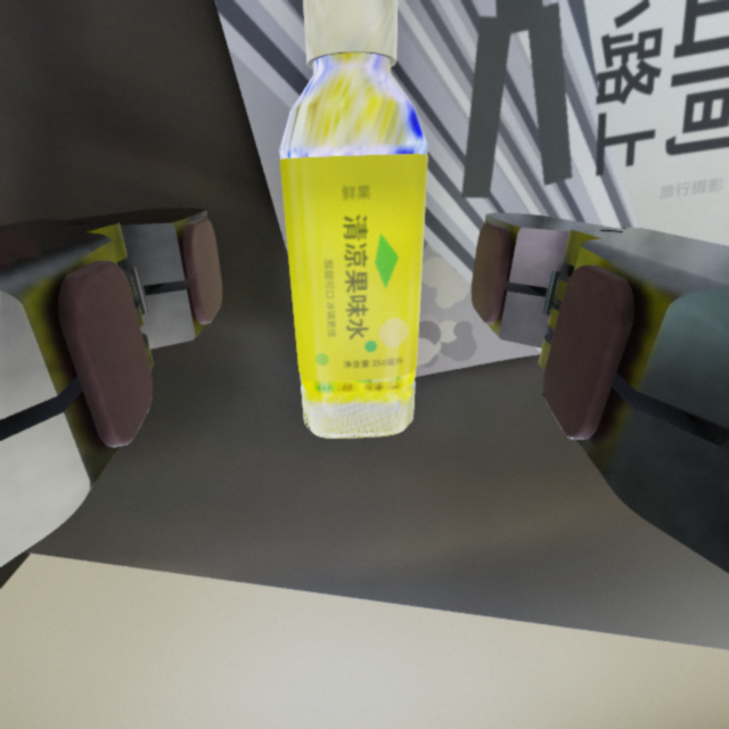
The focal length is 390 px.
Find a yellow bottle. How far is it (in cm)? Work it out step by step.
Position in the image: (333, 185)
Edges: (345, 53), (376, 436)
Apparent span = √((376 − 345)² + (436 − 53)²) = 384 px
Real span ≈ 14.7 cm
Depth = focal length × real span ÷ apparent span = 390 × 14.7 ÷ 384 = 14.9 cm
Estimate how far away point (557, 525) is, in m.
0.300
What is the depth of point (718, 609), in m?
0.355
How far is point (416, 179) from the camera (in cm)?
14.0
